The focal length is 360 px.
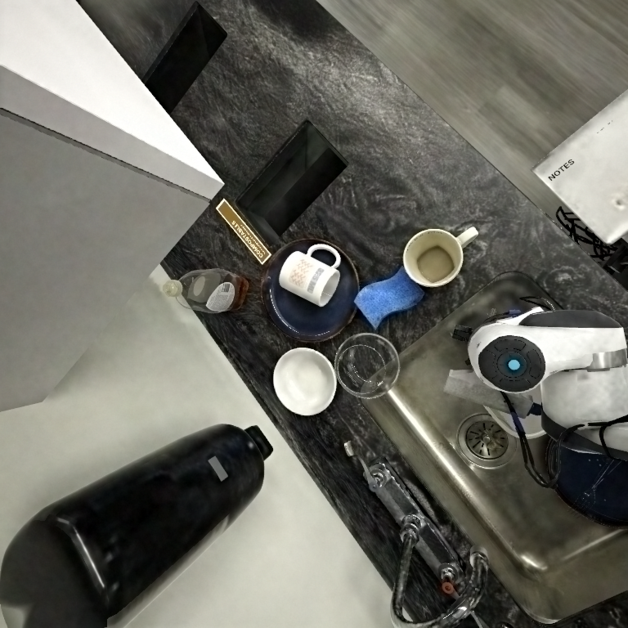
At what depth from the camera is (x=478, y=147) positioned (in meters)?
1.431

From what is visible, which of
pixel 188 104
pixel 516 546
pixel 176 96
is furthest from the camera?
pixel 176 96

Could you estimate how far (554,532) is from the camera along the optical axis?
745 millimetres

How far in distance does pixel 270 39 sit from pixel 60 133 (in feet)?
2.606

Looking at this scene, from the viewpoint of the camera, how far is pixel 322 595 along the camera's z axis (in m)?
0.509

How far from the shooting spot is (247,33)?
2.688 feet

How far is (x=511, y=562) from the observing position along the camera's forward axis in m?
0.752

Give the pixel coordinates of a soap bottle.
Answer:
(226, 291)

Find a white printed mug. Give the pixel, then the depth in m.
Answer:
[296,268], 0.692 m

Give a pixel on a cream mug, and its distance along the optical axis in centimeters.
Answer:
(423, 256), 68.3 centimeters

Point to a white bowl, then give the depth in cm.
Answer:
(299,385), 78.2 cm

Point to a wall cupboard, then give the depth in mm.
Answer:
[79,98], 197 mm

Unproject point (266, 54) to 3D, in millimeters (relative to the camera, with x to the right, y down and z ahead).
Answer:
(-107, -582, 803)

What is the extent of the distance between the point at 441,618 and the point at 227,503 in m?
0.286

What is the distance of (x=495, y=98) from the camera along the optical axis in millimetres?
1406

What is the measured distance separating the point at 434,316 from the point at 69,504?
60.3 cm

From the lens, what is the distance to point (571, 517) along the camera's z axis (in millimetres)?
735

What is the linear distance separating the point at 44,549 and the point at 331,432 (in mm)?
566

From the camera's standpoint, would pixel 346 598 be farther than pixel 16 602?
Yes

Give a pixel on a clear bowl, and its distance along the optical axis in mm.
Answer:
[371, 370], 727 mm

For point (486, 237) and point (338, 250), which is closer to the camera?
point (486, 237)

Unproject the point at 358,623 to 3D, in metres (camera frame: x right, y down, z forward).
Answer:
(0.065, 0.451, 0.522)

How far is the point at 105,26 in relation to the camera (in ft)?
3.206
